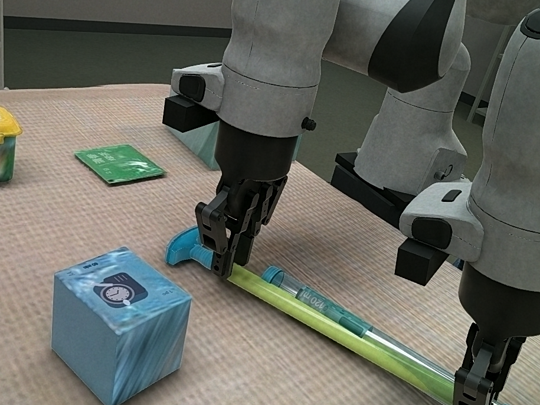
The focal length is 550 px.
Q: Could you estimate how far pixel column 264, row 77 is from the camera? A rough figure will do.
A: approx. 45 centimetres
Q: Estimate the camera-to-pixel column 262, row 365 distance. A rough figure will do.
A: approx. 50 centimetres
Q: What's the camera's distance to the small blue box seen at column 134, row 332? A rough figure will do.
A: approx. 40 centimetres
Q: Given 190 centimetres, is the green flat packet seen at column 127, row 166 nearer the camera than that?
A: yes
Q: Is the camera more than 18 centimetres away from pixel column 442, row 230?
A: yes
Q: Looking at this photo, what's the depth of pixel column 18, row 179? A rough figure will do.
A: approx. 69 centimetres
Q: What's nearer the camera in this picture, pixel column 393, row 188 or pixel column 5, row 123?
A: pixel column 5, row 123
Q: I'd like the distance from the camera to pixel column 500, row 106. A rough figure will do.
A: approx. 34 centimetres
